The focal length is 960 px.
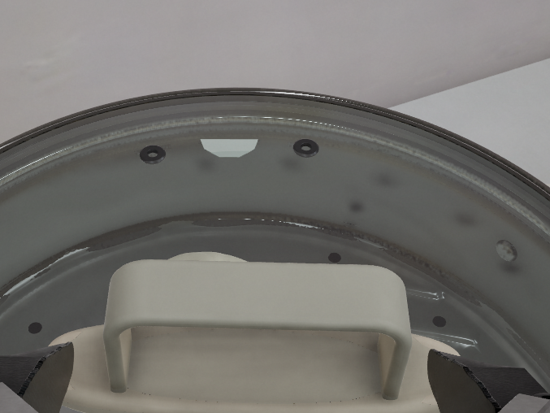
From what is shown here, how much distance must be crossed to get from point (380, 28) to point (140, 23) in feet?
0.625

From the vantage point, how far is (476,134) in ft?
2.326

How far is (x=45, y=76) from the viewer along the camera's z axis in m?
0.585

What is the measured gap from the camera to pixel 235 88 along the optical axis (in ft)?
1.283

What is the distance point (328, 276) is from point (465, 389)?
6.1cm

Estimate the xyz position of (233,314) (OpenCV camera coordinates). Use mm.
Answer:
(-11, 27, 243)

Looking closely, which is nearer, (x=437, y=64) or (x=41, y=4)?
(x=41, y=4)

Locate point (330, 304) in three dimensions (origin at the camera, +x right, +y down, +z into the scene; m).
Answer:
(0.014, 0.025, 0.246)

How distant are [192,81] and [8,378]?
47.4 centimetres

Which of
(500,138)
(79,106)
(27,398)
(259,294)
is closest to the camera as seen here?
(27,398)

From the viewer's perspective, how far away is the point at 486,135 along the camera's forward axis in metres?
0.709

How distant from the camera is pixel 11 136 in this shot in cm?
60.6

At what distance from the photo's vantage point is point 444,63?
752mm

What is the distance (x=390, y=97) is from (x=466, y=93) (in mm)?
58

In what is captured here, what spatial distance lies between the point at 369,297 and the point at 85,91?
40.0 centimetres

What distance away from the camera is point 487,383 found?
19.2 cm

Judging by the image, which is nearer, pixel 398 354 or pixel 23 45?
pixel 398 354

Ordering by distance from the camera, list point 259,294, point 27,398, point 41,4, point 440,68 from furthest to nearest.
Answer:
point 440,68 > point 41,4 > point 259,294 > point 27,398

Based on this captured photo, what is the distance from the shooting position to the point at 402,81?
0.745m

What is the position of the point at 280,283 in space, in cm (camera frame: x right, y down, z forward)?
(0.1, 2.0, 25.0)

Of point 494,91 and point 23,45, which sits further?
point 494,91

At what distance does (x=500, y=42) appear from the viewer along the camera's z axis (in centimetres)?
76.5

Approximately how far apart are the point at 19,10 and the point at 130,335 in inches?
12.74
